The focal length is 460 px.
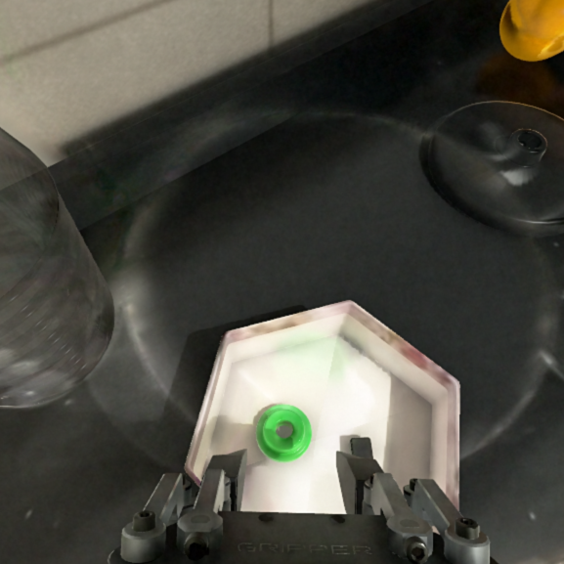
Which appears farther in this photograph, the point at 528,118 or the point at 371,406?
the point at 528,118

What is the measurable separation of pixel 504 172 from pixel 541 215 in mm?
46

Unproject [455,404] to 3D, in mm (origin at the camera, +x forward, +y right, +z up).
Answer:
(245, 92, -65)

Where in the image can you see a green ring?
(281, 451)

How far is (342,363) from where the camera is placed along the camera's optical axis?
299 millimetres

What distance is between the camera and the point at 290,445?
0.260m

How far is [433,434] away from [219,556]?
0.196 metres

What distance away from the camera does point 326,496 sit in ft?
0.850

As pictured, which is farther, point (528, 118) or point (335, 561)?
point (528, 118)

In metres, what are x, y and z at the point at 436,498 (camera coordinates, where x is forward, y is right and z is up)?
(0.131, 0.044, -0.061)

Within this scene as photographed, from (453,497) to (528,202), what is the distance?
23.6cm

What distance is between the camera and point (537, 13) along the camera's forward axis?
1.371 feet

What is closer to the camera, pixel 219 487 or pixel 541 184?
pixel 219 487

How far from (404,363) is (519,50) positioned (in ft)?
1.172

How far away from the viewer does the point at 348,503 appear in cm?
18.0

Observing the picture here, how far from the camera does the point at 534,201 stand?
1.161 ft

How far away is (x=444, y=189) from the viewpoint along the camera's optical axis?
37.2 cm

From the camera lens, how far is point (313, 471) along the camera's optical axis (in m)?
0.265
